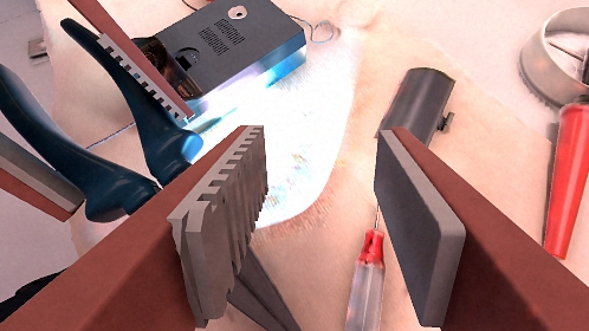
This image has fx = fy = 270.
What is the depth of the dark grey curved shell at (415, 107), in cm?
19.8
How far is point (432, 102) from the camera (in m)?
0.194
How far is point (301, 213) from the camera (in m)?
0.177
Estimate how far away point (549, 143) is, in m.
0.192
